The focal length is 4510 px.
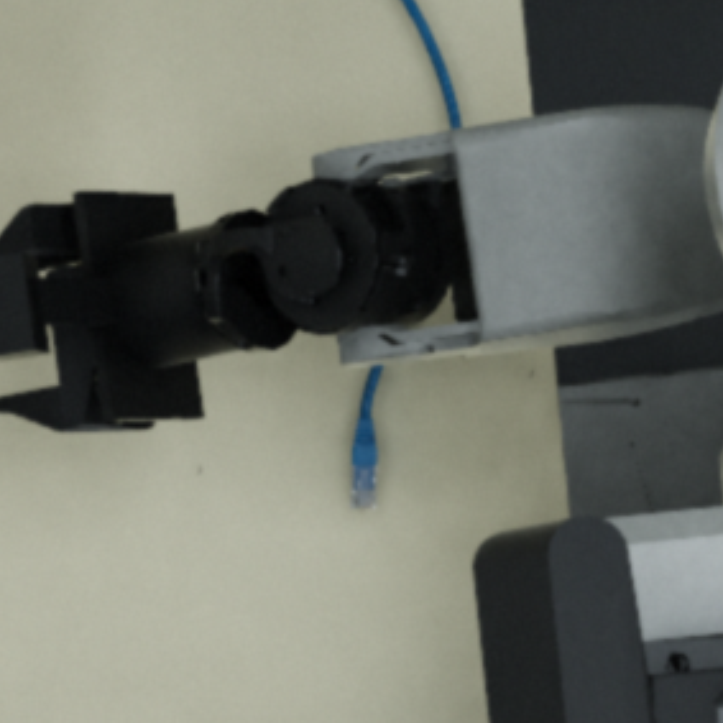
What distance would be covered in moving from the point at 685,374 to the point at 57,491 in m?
0.64

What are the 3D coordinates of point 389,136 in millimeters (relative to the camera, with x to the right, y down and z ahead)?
(14, -110, 2207)

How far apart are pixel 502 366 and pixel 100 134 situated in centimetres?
22.7

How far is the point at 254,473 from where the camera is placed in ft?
7.20

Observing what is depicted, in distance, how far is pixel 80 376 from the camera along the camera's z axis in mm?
1981

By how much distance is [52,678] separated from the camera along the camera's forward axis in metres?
2.19

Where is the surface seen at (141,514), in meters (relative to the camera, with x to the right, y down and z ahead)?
(-0.107, 0.074, 2.192)

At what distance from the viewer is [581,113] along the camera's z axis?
6.246 feet

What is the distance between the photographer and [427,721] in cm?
218.0

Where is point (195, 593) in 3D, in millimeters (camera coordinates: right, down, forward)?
(-80, 113, 2188)

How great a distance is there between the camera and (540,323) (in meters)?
1.90

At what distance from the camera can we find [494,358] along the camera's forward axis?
7.204 feet

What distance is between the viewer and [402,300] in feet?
6.29

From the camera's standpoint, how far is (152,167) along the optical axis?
7.245ft
